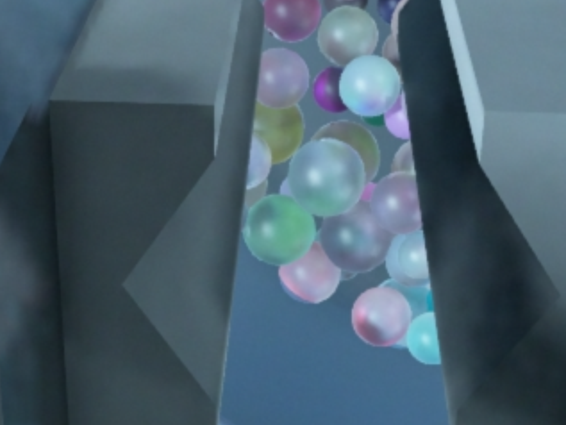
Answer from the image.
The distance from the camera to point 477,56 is 7 centimeters.
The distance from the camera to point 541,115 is 6 centimeters.
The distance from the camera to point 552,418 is 7 centimeters.
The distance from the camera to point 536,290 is 7 centimeters.
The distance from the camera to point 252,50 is 11 centimeters.
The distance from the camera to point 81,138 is 6 centimeters.
